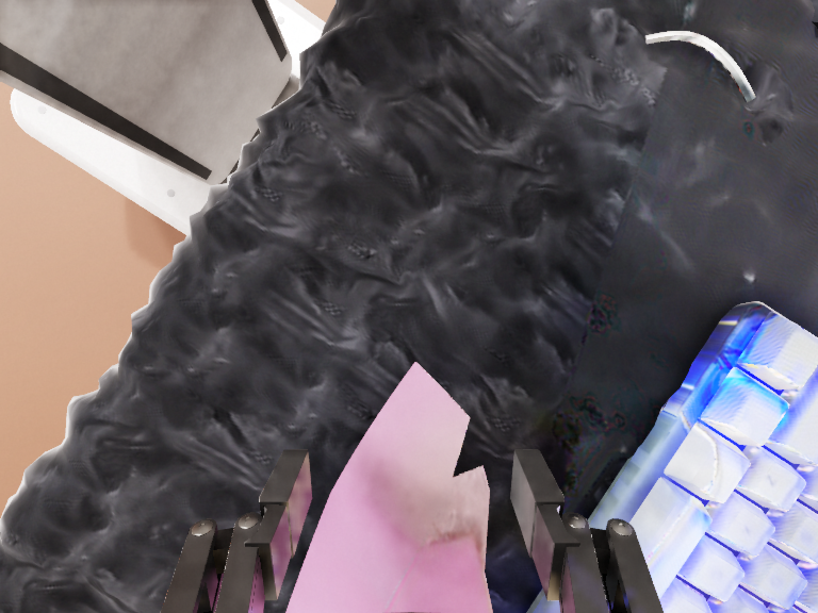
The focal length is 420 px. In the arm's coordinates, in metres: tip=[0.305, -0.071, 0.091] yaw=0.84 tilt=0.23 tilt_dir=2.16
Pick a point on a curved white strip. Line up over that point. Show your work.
Curved white strip: at (653, 37)
Where the gripper would land: (409, 468)
Gap right in the image ≈ 0.090 m
Gap up in the image ≈ 0.147 m
Image right, in the arm's axes = (cos(yaw), sin(yaw)) = (cos(0.84), sin(0.84)) = (0.667, 0.745)
Image up, in the arm's axes = (-sin(yaw), cos(yaw)) = (-0.745, 0.667)
Move = gap right × image right + gap up × image up = 0.090 × (0.667, 0.745) + 0.147 × (-0.745, 0.667) = (-0.049, 0.165) m
Target = tip + move = (0.305, -0.071) + (-0.049, 0.165) = (0.256, 0.094) m
Distance to move = √((-0.049)² + 0.165²) = 0.172 m
Lined up already (within 0.02 m)? 0.172 ≥ 0.02, so no
